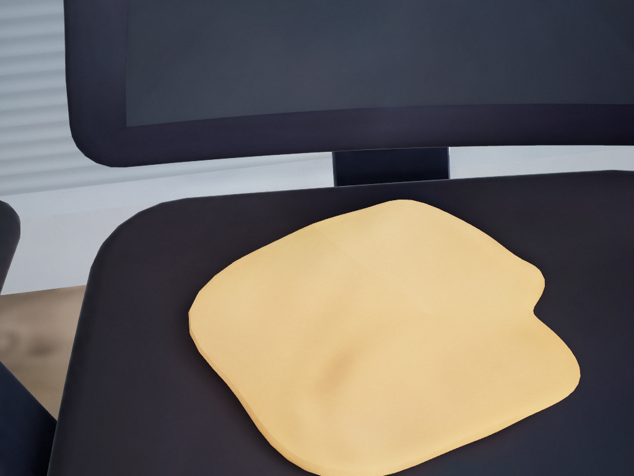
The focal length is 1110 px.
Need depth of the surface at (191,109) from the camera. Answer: The range from the camera to the surface at (191,109) is 78.1 centimetres.
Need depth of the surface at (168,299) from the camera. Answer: The range from the camera to the surface at (168,299) is 75.1 centimetres.
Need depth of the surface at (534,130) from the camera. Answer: The range from the camera to the surface at (534,130) is 79.4 centimetres.
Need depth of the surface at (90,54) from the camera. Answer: The range from the camera to the surface at (90,54) is 73.5 centimetres.
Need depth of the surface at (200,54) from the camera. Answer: The range from the camera to the surface at (200,54) is 76.2 centimetres.
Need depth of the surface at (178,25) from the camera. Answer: The range from the camera to the surface at (178,25) is 74.6 centimetres.
